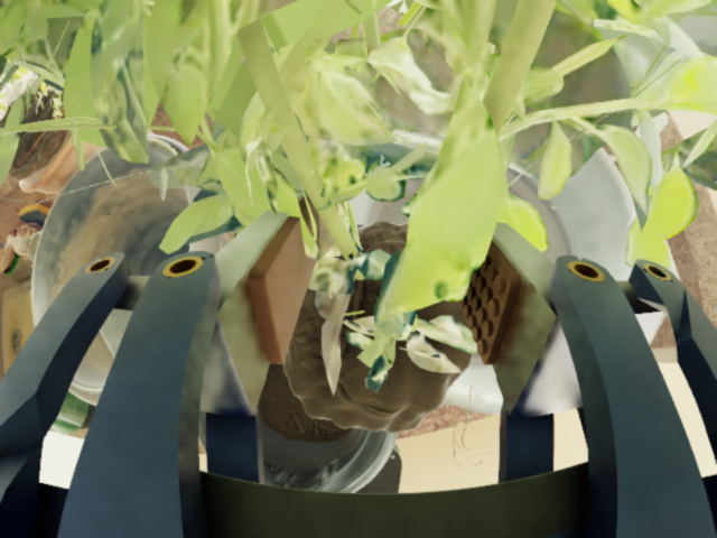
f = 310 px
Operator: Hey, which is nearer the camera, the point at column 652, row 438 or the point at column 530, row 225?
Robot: point at column 652, row 438
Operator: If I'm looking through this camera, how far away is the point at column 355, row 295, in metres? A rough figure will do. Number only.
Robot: 0.12
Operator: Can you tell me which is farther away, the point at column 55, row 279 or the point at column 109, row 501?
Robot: point at column 55, row 279
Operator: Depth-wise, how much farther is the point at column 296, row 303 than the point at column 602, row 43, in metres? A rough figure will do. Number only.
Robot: 0.04
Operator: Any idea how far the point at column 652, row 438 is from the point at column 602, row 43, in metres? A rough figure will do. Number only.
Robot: 0.06
